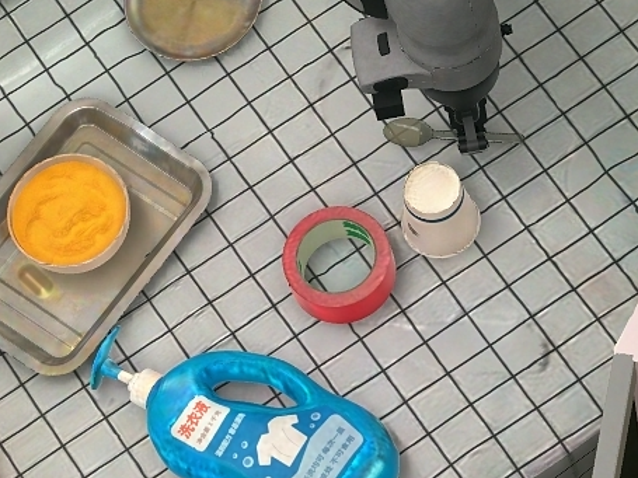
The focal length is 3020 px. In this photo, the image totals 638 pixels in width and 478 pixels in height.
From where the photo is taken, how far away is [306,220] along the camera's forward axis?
2.77 metres

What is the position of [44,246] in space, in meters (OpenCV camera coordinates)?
(-0.254, 0.006, 2.790)

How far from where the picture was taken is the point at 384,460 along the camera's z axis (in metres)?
2.65

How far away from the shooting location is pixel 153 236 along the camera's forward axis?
282.6 centimetres

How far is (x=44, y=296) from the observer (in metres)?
2.82

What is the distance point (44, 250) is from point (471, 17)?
1.641ft

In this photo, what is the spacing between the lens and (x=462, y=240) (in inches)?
108.87

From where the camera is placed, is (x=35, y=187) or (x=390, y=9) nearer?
(x=390, y=9)

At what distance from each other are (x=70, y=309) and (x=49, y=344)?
0.04m

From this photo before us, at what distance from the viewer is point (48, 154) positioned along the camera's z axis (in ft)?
9.41

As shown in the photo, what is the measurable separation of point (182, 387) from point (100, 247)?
0.17 m

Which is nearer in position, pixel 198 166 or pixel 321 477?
pixel 321 477

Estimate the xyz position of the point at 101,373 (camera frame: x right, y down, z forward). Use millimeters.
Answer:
(-198, 122, 2749)

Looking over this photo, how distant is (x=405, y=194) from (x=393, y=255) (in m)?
0.08

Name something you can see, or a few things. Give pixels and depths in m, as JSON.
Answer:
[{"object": "clear spoon", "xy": [411, 129], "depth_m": 2.831}, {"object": "blue pump bottle", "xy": [323, 447], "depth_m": 2.656}, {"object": "white paper cup", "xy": [443, 201], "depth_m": 2.714}, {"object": "red tape roll", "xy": [345, 217], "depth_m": 2.762}]

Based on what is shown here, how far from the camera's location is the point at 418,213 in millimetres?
2714

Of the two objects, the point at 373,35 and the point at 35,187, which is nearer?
the point at 373,35

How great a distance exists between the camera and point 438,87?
2633mm
